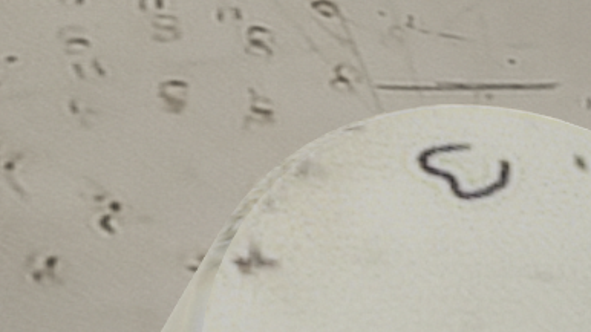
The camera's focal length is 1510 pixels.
(1) depth from camera for the spot at pixel (313, 210)
A rough figure will do.
Solution: The depth is 6 inches.
(2) Q: distance between the spot at pixel (222, 265) and the spot at pixel (418, 139)? A rough figure will do.
Solution: About 1 inch.
(3) Determine whether the spot at pixel (227, 297) is positioned at a distance of less than 10 inches from the camera. Return a boolean.
Solution: True
(4) Depth estimate for the spot at pixel (418, 139), please. A rough figure will do.
Solution: Around 6 inches.
